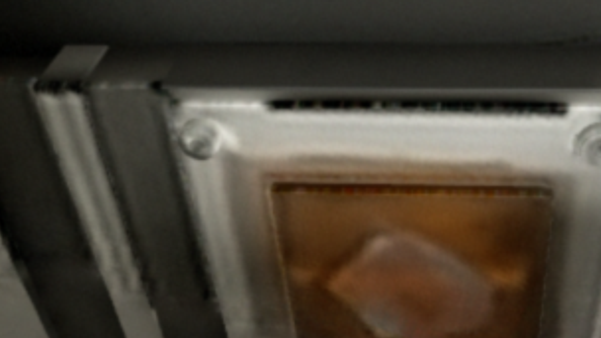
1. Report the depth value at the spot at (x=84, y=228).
In this image, the depth of the spot at (x=84, y=228) is roughly 0.138 meters.
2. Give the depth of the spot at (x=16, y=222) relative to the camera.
The estimated depth of the spot at (x=16, y=222) from the camera is 0.140 meters.
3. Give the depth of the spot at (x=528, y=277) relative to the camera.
From the lens, the spot at (x=528, y=277) is about 0.116 meters away.
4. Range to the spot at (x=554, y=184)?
The depth of the spot at (x=554, y=184) is 0.106 meters.
